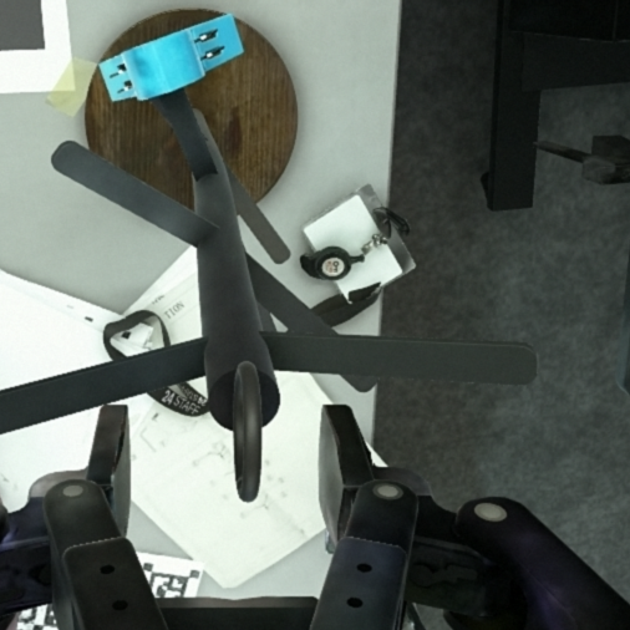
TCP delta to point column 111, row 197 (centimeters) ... left by 4.0, up by 3.1, forward by 11.9
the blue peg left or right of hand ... left
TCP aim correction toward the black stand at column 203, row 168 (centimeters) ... left by 0.7, up by 1.6
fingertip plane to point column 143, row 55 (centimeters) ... 20.2
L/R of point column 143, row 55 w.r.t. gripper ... left
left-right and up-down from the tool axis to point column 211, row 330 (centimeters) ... left by 0.4, up by 0.9
